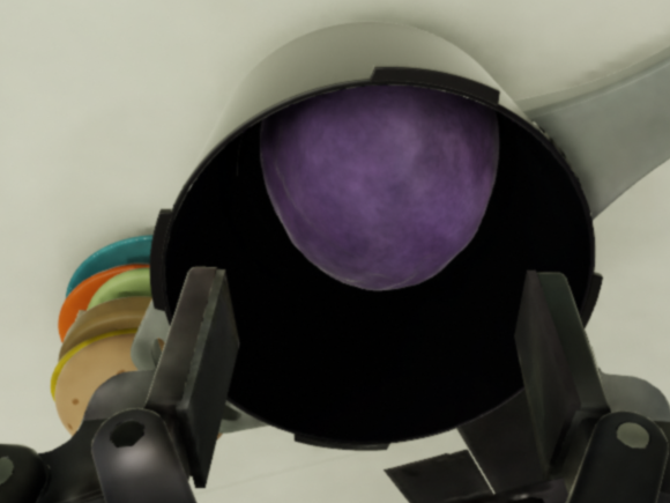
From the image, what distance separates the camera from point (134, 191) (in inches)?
10.27

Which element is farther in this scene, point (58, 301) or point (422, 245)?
point (58, 301)

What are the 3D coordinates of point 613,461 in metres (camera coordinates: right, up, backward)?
(0.043, -0.033, -0.099)

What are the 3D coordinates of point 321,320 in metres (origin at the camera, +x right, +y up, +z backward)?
(-0.005, -0.026, -0.243)

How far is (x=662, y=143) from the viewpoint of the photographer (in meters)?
0.16

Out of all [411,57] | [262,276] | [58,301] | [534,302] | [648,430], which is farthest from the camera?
[58,301]

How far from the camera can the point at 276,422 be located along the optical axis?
19.5cm

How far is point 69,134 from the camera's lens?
24.7cm

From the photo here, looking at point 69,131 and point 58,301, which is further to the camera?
point 58,301

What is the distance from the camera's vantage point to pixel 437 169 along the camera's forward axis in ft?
0.51

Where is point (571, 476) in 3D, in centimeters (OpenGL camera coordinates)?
(4.3, -4.1, -11.7)

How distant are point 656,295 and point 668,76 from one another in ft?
0.52

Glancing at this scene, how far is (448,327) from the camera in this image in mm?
230

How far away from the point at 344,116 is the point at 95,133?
127mm

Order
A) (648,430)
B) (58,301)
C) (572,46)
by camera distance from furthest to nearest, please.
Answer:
(58,301) → (572,46) → (648,430)

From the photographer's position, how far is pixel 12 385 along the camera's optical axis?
13.35 inches

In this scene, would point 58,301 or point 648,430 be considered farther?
point 58,301

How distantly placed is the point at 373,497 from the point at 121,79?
0.915 ft

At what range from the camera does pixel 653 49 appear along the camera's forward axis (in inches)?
8.39

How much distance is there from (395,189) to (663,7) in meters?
0.12

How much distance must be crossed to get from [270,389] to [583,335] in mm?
108

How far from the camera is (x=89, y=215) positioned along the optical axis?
269mm

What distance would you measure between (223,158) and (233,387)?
0.08 meters
